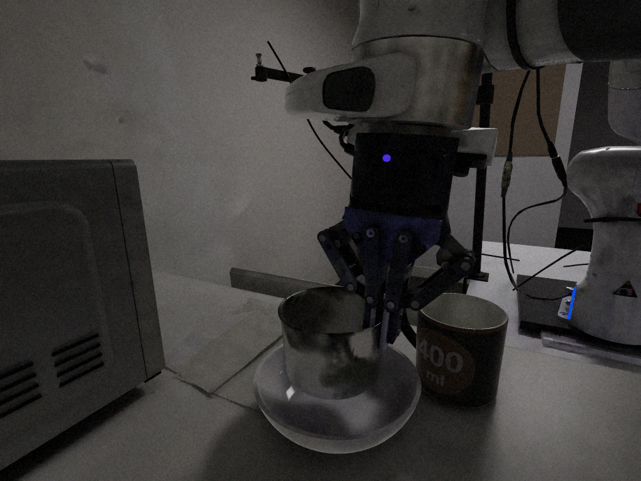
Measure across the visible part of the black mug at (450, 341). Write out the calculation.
Actual size ≈ 12.4 cm
Endpoints: (442, 402), (458, 293)
Size in pixels = √((458 − 442)² + (402 − 293)²) = 110 px
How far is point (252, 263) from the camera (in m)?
2.03
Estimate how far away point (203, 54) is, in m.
1.56
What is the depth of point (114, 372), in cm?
33.1
